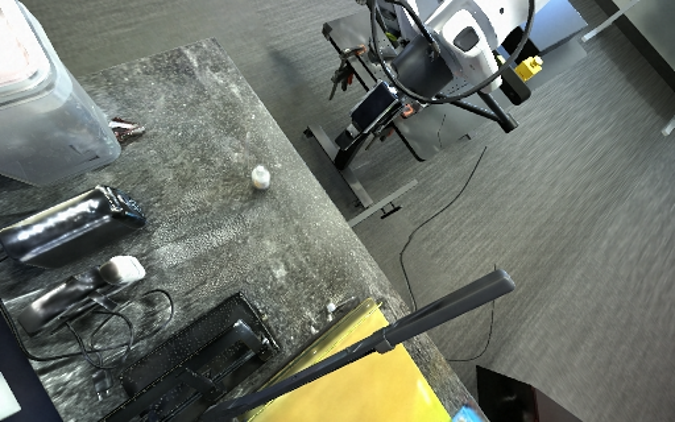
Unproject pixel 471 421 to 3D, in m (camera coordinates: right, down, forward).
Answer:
(0.304, 0.477, 0.600)

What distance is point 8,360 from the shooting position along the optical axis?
16.54 inches

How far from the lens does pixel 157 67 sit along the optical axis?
2.100ft

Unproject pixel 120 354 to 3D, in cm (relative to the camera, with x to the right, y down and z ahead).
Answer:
(-39.1, 25.8, 47.7)

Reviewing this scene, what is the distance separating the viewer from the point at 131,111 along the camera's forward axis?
59.7 centimetres

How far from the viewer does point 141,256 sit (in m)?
0.526

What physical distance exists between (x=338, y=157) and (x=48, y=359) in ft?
4.198

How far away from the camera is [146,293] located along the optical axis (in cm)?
50.6

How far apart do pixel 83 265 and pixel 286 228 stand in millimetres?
384

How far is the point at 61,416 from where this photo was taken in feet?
1.430

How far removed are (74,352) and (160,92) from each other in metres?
0.549

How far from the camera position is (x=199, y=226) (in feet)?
1.863

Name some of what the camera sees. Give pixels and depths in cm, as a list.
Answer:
- clip (117, 121): 56.1 cm
- yellow rectangular slab (342, 380): 50.9 cm
- black electric pencil sharpener (94, 227): 44.2 cm
- small black white appliance (49, 322): 42.5 cm

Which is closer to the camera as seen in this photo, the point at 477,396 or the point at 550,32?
the point at 550,32

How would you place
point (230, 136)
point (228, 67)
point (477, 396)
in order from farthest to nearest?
point (477, 396)
point (228, 67)
point (230, 136)

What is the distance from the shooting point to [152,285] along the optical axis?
0.517 m

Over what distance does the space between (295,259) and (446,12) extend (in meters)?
0.500

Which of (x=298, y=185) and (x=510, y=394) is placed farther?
(x=510, y=394)
